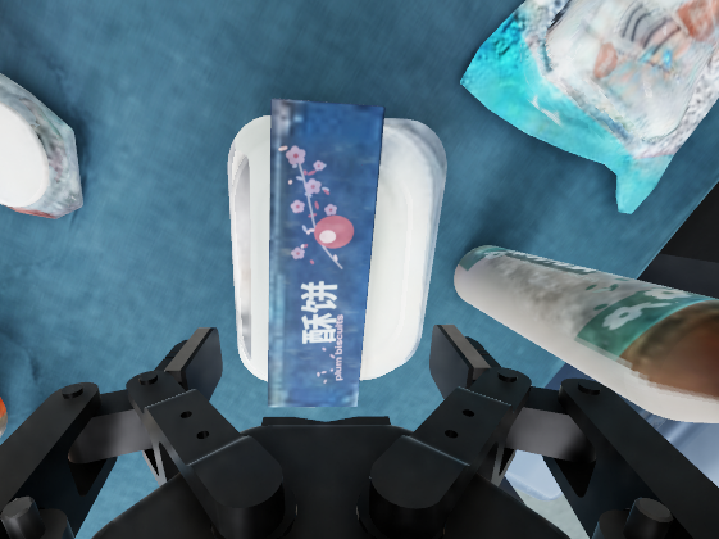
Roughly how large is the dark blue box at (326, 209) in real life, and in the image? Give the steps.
True size ≈ 17.3 cm
Edge pixels: (324, 406), (328, 102)
Size in pixels = √((328 - 324)² + (406 - 102)²) = 304 px
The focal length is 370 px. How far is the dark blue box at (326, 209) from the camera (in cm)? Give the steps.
Depth = focal length · true size / size in pixels = 370 · 17.3 / 304 = 21.1 cm
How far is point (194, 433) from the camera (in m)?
0.076
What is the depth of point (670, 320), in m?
0.144
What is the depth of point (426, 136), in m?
0.227
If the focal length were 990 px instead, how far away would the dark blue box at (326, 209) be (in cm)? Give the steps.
Depth = focal length · true size / size in pixels = 990 · 17.3 / 304 = 56.3 cm
